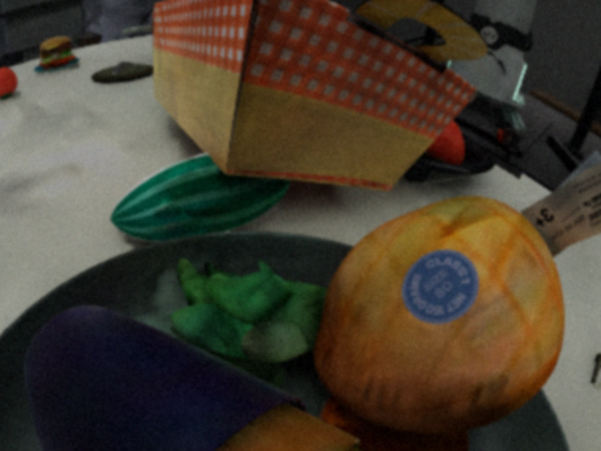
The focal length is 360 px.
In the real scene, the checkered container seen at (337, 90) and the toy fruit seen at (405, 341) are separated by 13 cm, point to point.
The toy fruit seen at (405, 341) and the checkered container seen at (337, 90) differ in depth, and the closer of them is the toy fruit.
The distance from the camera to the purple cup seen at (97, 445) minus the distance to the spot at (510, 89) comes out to -50 cm.
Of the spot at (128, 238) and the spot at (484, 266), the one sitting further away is the spot at (128, 238).
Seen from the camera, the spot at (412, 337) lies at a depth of 9 cm.
